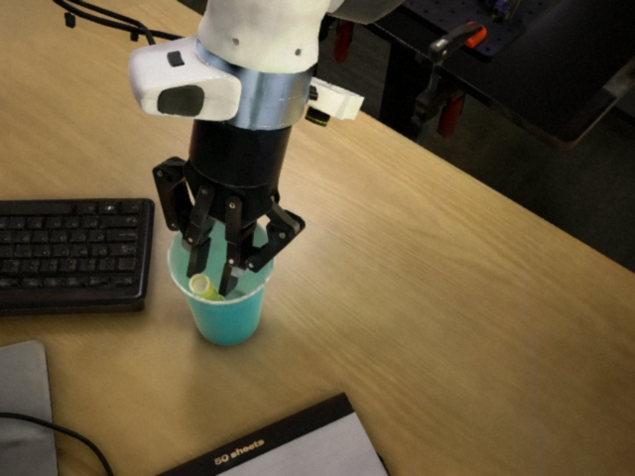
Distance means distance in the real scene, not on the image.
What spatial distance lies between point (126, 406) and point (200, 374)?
7.5cm

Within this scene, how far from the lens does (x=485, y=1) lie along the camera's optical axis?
102.7 centimetres

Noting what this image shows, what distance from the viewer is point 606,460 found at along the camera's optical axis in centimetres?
70.4

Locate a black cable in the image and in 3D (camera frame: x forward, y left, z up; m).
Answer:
(100, 456), at (0.663, 0.191, -0.193)

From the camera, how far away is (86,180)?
85.0 cm

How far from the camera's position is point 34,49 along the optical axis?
96.0cm

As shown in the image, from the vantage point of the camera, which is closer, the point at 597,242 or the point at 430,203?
the point at 430,203

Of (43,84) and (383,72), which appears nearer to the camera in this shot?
(43,84)

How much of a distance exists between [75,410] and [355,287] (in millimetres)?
301

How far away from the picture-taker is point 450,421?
717mm

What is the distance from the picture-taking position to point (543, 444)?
27.92 inches

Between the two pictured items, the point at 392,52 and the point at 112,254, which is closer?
the point at 112,254

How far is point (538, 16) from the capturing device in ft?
3.35

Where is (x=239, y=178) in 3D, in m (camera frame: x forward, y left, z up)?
(0.567, 0.059, 0.045)

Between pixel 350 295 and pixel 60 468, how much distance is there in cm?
32.4

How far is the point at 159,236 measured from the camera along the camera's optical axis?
2.672 feet

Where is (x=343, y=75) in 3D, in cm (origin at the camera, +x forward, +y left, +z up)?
(200.7, -7.0, 43.3)

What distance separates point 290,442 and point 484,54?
1.865ft

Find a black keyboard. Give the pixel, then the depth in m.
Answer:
(84, 274), 0.758 m
